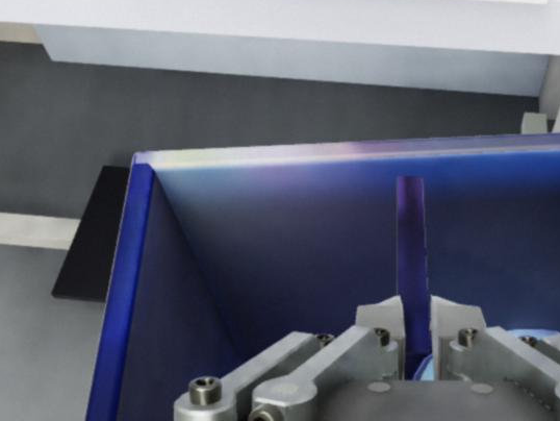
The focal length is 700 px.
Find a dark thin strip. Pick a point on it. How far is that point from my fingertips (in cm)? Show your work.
Where the fingertips would meet: pixel (413, 304), depth: about 23.2 cm
Dark thin strip: pixel (408, 229), depth: about 25.6 cm
Ahead = object depth - fingertip depth = 25.6 - 23.2 = 2.4 cm
Right of the fingertips: about -0.1 cm
Down from the fingertips: about -2.3 cm
Distance = sqrt(ahead^2 + right^2 + down^2) = sqrt(2.4^2 + (-0.1)^2 + (-2.3)^2) = 3.3 cm
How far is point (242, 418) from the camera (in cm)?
12.2
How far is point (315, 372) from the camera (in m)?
0.127
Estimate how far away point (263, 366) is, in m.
0.129
